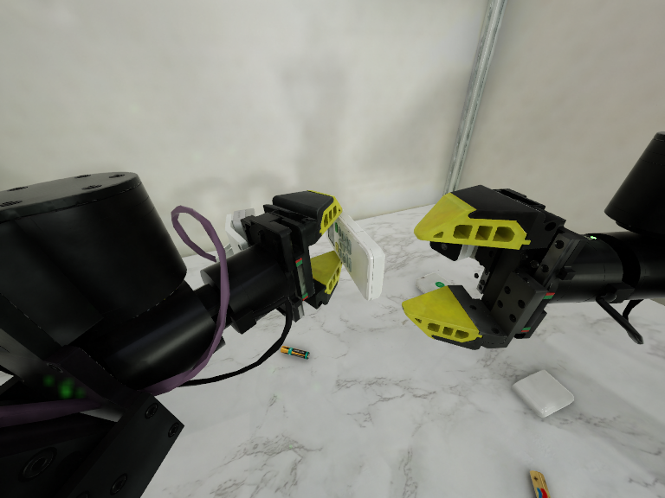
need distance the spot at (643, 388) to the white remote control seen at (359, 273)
Somewhere around 39.2cm.
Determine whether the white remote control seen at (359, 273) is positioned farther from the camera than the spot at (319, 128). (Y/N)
N
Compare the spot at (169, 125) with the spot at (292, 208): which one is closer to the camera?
The spot at (292, 208) is nearer.
